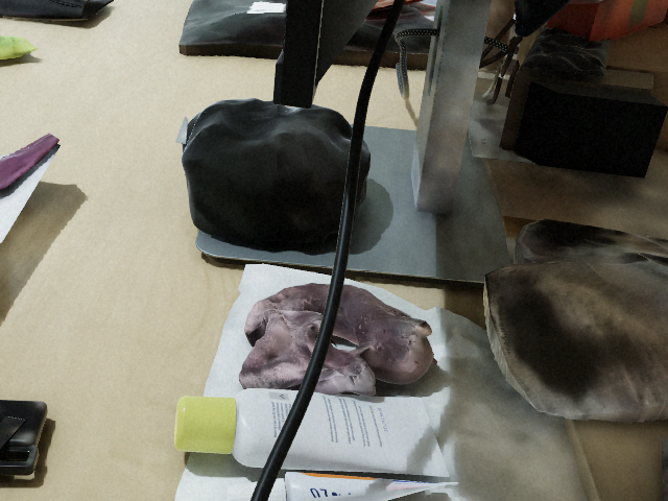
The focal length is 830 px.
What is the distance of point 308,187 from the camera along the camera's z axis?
20.16 inches

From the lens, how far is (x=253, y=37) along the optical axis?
0.888 m

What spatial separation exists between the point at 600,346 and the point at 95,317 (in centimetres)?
26.9

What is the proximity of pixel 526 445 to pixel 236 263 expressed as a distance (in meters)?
0.212

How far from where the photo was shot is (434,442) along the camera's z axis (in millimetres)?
385

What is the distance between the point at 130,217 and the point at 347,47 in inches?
16.24

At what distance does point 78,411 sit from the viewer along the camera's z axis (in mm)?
390

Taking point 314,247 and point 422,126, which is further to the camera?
point 422,126

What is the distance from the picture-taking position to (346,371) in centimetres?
40.6

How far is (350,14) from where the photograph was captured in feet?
1.057

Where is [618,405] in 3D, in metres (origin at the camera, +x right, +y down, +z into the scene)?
(0.137, 0.074, 0.398)

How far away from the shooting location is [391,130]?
723 mm

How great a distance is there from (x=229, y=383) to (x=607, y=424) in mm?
186

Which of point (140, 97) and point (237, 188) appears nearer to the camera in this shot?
point (237, 188)

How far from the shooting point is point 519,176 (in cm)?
64.9

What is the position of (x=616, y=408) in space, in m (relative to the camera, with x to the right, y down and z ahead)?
(0.135, 0.076, 0.398)

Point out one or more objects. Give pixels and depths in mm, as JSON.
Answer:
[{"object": "black carton", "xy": [603, 117], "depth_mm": 652}, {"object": "green packet", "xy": [12, 44], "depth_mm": 798}, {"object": "dark purple cloth", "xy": [18, 163], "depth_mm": 539}, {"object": "crumpled brown bag", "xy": [610, 293], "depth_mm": 443}]

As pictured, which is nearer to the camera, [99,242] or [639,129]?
[99,242]
